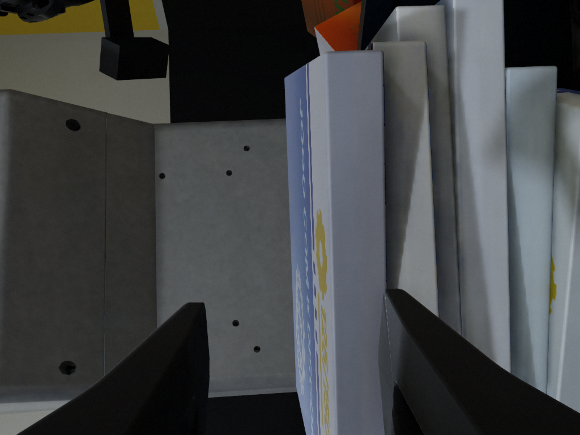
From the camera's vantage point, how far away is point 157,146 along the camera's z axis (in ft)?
1.515

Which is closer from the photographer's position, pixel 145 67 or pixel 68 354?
pixel 68 354

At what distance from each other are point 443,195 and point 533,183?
0.023 metres

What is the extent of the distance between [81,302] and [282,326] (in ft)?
0.408

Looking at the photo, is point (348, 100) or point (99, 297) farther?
point (99, 297)

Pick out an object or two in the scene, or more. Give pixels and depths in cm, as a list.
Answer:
- white flat box (483, 290): 16.6 cm

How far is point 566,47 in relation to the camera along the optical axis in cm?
34.2

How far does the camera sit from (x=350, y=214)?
14.7cm

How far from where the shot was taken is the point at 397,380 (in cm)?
8.9

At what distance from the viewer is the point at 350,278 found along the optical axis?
0.149 m

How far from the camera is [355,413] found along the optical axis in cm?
15.4

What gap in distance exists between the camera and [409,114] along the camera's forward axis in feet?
0.503

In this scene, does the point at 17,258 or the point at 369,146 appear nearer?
the point at 369,146

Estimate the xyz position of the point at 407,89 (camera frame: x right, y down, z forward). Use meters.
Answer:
(0.027, -0.029, 0.153)

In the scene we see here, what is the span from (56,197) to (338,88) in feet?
0.997

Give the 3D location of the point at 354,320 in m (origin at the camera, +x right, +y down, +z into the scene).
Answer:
(0.014, 0.023, 0.151)

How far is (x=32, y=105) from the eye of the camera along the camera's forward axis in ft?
1.346

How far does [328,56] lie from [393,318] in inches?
2.69
